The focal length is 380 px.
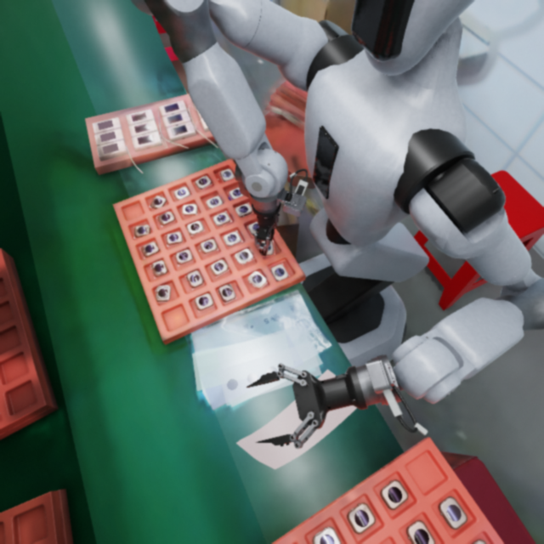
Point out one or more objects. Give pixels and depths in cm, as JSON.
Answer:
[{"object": "flat sheet", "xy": [216, 394], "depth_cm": 88.4}, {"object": "pink tray", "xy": [146, 131], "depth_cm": 123.3}]

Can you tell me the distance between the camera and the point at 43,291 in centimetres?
101.6

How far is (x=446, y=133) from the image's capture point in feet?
1.932

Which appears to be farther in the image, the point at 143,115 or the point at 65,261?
the point at 143,115

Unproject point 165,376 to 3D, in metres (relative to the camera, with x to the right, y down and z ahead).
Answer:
(-0.256, 0.250, 0.910)

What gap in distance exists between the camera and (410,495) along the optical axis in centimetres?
71.0

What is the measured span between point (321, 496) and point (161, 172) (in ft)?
3.300

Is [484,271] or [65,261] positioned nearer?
[484,271]

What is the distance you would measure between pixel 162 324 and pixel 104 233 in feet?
1.189

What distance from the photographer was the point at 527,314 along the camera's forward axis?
703 millimetres

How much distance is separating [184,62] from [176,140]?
629 mm

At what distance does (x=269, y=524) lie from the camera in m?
0.769

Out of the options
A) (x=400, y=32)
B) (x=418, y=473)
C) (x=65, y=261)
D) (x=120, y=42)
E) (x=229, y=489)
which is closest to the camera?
(x=400, y=32)

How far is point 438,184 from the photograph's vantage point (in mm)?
578

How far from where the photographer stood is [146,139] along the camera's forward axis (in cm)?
121.5

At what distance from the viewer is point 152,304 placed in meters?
0.967

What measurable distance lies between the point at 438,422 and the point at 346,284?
0.744 metres

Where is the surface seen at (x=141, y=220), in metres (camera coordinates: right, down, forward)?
(-0.376, -0.148, 1.093)
